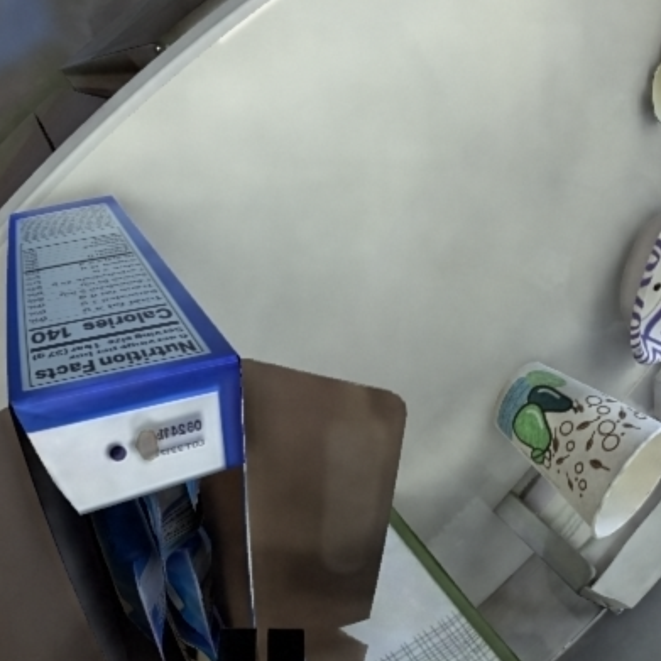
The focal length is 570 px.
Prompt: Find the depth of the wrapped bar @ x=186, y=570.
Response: 15.5 cm.

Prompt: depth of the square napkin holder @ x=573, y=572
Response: 39.7 cm.

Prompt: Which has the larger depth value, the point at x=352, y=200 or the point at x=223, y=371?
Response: The point at x=352, y=200.

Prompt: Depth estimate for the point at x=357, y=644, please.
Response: 13.4 cm.

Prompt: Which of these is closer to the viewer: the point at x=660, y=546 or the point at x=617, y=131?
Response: The point at x=617, y=131.

